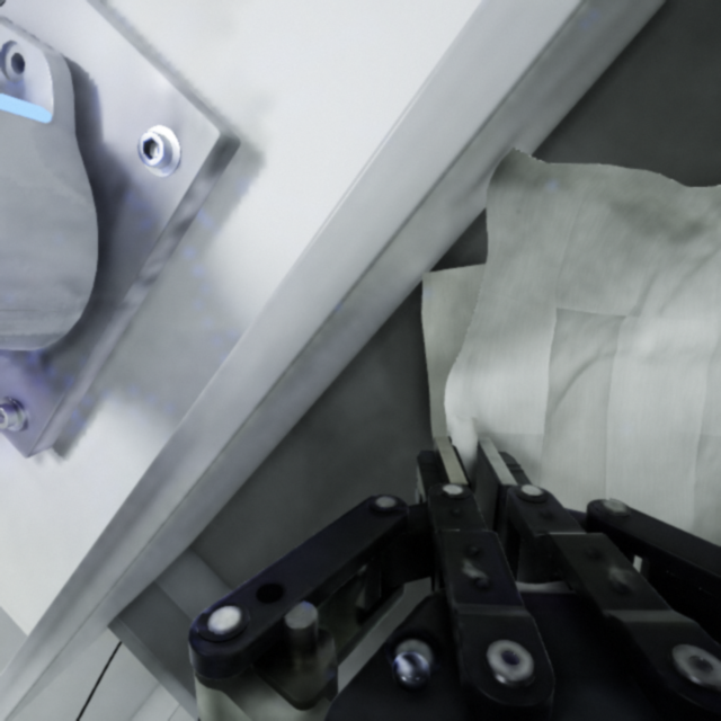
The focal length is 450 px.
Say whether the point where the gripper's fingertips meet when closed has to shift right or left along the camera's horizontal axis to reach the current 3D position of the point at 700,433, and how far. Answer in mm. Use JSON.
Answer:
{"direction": "right", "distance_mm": 108}

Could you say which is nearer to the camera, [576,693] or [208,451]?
[576,693]

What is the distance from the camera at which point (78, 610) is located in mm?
196

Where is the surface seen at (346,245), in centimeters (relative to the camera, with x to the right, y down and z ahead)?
(-0.4, -3.1, 11.8)

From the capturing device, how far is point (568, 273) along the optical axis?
0.169 metres

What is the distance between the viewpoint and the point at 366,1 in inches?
7.24

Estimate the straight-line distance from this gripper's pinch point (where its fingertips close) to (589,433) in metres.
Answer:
0.063

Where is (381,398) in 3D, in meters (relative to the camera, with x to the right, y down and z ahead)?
(0.013, 0.023, 0.268)

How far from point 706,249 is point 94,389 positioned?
328mm

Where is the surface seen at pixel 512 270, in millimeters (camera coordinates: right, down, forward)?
(53, -31, 156)

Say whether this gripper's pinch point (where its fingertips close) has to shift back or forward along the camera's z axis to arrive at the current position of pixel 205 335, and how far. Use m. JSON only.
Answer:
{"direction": "forward", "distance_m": 0.082}

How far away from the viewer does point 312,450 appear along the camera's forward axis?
0.293 meters

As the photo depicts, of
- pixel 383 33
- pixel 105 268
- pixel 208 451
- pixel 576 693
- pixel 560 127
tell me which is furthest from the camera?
pixel 105 268

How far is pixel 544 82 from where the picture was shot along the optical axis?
117mm

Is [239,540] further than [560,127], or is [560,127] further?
[239,540]

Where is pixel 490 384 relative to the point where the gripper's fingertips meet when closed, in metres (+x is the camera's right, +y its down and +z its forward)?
(0.012, -0.029, 0.003)

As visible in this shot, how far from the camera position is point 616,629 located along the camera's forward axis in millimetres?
69

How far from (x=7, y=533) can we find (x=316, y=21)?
0.406 m

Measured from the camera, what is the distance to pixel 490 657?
6.1cm

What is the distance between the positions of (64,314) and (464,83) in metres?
0.221

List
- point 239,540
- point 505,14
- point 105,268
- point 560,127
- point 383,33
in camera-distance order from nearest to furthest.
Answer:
point 505,14 < point 383,33 < point 560,127 < point 105,268 < point 239,540

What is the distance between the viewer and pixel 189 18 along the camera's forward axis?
0.208 metres

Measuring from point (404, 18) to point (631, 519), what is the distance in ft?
0.648

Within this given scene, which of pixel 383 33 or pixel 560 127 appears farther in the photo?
pixel 560 127

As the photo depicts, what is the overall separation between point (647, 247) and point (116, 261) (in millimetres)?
242

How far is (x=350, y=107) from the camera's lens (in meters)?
0.195

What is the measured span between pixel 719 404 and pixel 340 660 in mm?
187
